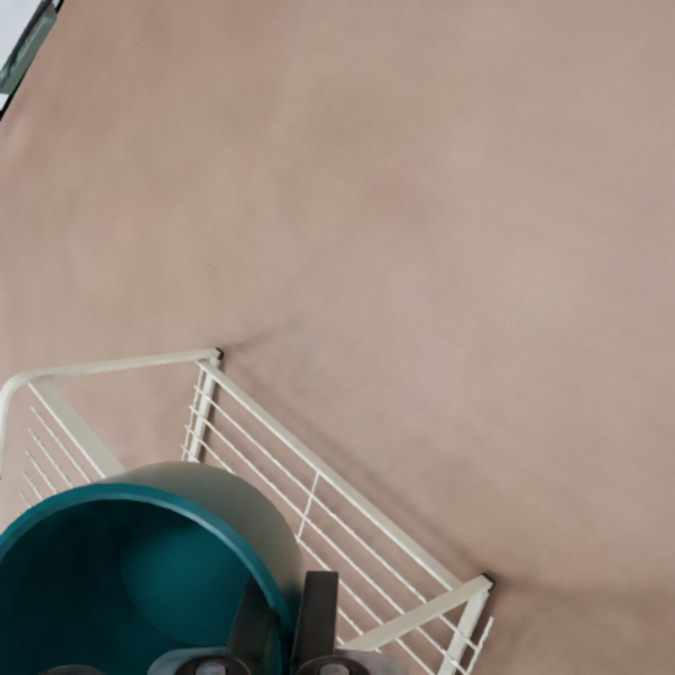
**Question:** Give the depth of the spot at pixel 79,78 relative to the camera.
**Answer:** It's 76.2 centimetres away.

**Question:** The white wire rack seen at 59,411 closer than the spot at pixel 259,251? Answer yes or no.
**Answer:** yes

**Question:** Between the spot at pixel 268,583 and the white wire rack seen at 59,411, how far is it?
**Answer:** The distance is about 39.3 centimetres.

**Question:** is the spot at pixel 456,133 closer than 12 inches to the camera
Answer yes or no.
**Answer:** no

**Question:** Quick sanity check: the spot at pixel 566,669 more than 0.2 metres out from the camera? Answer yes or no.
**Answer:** yes

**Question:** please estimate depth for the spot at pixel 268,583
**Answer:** 13.8 centimetres from the camera.

